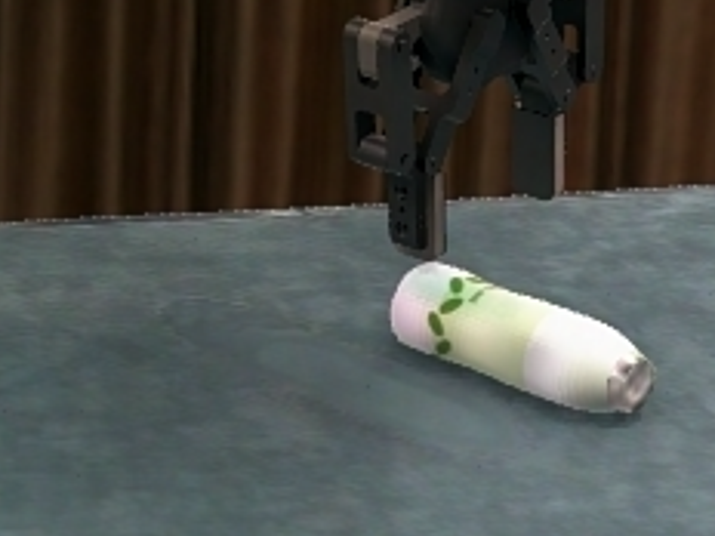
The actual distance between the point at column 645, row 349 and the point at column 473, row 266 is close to 0.11 m.
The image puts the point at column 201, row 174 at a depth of 2.21 m.
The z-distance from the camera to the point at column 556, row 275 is 1.81 m.
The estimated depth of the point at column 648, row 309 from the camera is 1.78 m.
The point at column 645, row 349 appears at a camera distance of 1.74 m.
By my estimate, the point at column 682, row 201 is 1.88 m from the camera.
